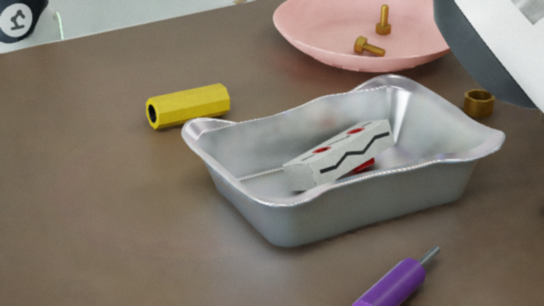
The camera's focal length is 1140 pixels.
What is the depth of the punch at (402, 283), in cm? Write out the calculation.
Real span ≈ 2.1 cm
Edges: (390, 270), (411, 294)
Apparent span = √((411 - 390)² + (294 - 270)²) = 32 px
Distance = focal length · real span / apparent span = 1140 · 2.1 / 32 = 74.8 cm
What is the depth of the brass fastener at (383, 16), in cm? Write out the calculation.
Real span ≈ 3.2 cm
Edges: (383, 5), (383, 35)
Apparent span = 35 - 5 = 30 px
Distance = focal length · real span / apparent span = 1140 · 3.2 / 30 = 121.6 cm
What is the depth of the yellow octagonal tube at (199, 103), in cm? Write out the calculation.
Real span ≈ 7.4 cm
Edges: (147, 114), (229, 97)
Apparent span = √((229 - 147)² + (114 - 97)²) = 84 px
Distance = focal length · real span / apparent span = 1140 · 7.4 / 84 = 100.4 cm
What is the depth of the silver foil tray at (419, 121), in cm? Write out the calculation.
Real span ≈ 22.0 cm
Edges: (217, 188), (487, 126)
Apparent span = √((487 - 217)² + (188 - 126)²) = 277 px
Distance = focal length · real span / apparent span = 1140 · 22.0 / 277 = 90.5 cm
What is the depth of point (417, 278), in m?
0.773
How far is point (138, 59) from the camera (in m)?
1.134
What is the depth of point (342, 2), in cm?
124.4
